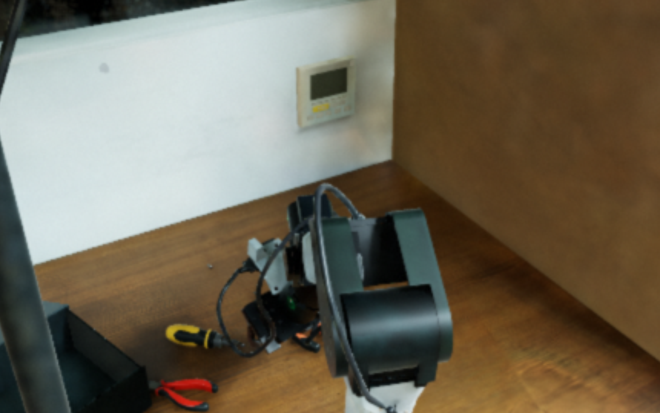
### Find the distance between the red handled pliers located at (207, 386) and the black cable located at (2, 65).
78.5 cm

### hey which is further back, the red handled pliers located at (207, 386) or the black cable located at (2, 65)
The red handled pliers

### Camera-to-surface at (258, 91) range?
133.3 cm

